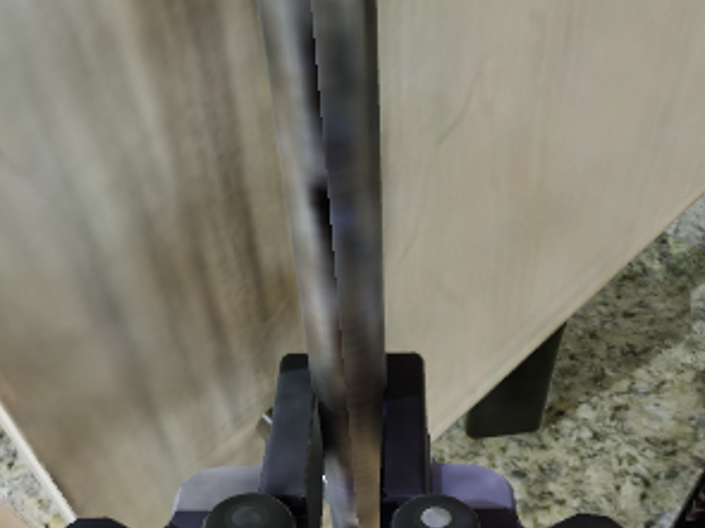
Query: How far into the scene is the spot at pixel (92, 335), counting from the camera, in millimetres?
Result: 157 millimetres.
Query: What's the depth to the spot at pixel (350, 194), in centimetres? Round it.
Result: 12 centimetres.
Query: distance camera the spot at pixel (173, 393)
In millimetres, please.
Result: 184 millimetres.
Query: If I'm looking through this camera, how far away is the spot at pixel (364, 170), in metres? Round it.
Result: 0.12 metres.
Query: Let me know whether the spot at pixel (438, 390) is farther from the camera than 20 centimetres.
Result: Yes.
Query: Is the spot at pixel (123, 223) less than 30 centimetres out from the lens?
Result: Yes.
